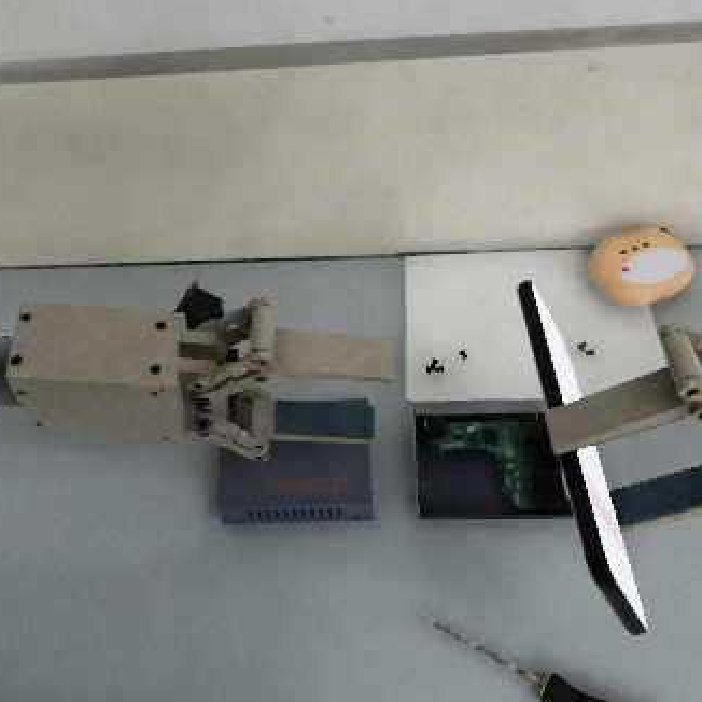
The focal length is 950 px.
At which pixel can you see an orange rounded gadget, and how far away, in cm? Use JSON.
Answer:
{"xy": [664, 270], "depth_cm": 65.9}

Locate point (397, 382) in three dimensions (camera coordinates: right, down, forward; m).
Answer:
(0.031, 0.020, 0.657)

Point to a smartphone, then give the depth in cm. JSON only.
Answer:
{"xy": [588, 511], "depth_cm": 40.8}

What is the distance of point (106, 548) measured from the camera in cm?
60.2

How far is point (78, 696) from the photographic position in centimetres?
55.4

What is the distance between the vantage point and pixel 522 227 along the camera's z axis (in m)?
0.692

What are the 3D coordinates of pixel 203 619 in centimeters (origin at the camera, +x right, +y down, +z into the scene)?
(-8.9, 15.9, 57.5)

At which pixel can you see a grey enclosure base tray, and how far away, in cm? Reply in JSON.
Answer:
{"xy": [436, 474], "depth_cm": 61.6}

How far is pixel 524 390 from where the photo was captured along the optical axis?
2.117 feet

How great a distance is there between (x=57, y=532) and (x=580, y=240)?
1.371 feet

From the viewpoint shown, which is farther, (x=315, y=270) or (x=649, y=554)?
(x=315, y=270)

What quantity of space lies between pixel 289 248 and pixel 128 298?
0.421 ft

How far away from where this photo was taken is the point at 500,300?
2.252 ft

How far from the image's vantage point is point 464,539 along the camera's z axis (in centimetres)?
59.4

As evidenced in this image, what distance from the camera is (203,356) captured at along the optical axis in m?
0.468

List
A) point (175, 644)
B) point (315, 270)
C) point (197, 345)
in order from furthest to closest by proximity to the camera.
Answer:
point (315, 270) > point (175, 644) > point (197, 345)

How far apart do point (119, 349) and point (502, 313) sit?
1.046ft

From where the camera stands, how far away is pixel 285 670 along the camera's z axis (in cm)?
55.7

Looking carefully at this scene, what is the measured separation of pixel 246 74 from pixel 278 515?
275mm
